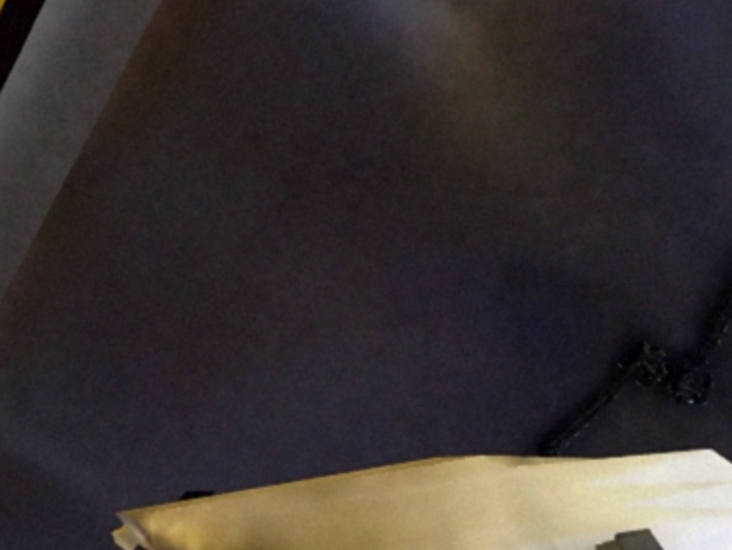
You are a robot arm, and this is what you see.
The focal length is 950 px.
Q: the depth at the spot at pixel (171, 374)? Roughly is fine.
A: 12 inches
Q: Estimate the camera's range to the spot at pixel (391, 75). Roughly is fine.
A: 11 inches
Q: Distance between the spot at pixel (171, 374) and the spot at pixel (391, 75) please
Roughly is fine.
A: 4 inches
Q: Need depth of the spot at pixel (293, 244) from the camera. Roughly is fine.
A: 11 inches
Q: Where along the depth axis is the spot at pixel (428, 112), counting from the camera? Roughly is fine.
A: 11 inches
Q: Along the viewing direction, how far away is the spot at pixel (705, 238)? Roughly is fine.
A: 11 inches
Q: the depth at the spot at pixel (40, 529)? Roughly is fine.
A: 12 inches
